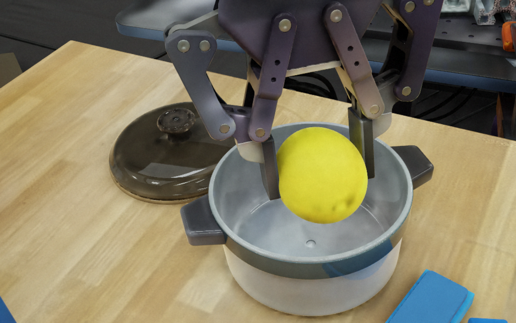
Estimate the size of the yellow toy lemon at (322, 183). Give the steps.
Real size ≈ 5.3 cm
Edges: (318, 127), (326, 223)
Size in the image = sqrt((326 - 318)^2 + (223 - 127)^2) = 96 px
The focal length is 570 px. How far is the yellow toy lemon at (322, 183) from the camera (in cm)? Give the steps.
Distance = focal length * real size / size in the image = 570 * 5.3 / 96 = 31.5 cm
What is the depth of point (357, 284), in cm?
33.2
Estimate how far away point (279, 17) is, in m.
0.267
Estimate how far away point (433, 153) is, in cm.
45.5
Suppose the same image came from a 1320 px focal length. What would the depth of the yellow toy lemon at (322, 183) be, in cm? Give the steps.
Distance = focal length * real size / size in the image = 1320 * 5.3 / 96 = 72.9 cm
